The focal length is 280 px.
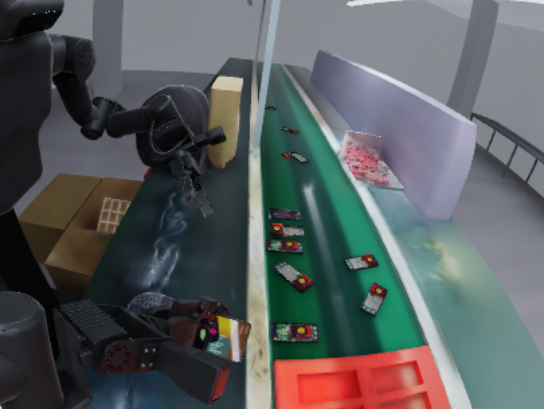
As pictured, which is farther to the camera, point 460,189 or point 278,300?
point 460,189

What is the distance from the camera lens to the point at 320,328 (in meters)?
0.630

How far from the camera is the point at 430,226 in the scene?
3.403 feet

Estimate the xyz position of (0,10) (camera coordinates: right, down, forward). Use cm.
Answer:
(-34.6, -24.2, 17.8)

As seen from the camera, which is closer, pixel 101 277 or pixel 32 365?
pixel 32 365

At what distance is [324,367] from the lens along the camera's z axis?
0.522 metres

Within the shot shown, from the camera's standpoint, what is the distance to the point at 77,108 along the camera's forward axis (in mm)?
622

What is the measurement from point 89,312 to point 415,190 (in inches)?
48.37

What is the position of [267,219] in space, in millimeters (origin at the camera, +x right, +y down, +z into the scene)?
(-13, 51, 943)

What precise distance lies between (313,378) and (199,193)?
1.683 feet

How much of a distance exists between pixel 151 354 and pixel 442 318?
758mm

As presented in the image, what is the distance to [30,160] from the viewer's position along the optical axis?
1.359 feet

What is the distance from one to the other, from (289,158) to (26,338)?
1285 millimetres

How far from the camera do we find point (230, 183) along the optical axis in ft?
3.511

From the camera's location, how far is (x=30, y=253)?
0.597 metres

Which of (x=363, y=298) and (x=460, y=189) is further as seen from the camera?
(x=460, y=189)

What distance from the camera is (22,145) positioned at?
376mm
